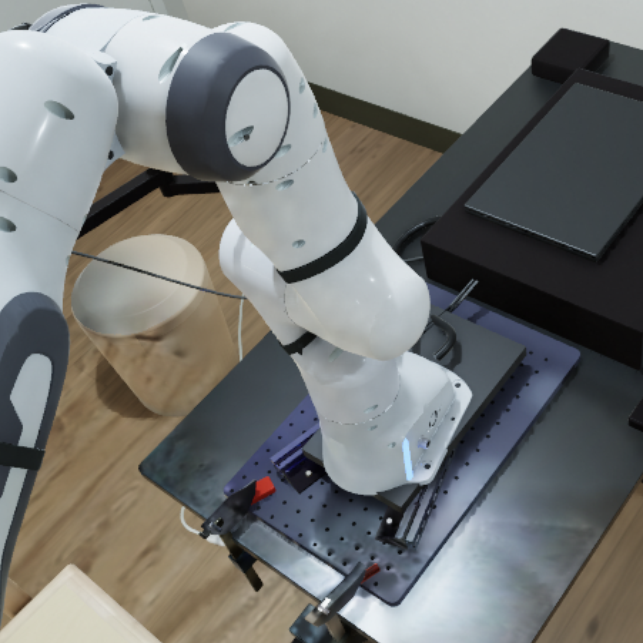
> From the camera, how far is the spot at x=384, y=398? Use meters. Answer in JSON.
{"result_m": 1.08}
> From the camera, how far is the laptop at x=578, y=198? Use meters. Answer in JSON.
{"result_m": 1.37}
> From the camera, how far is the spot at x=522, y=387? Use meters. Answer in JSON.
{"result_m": 1.28}
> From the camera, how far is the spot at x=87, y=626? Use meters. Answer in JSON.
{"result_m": 1.24}
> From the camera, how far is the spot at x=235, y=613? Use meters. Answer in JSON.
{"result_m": 2.05}
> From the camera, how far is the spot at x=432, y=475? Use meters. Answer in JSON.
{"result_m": 1.18}
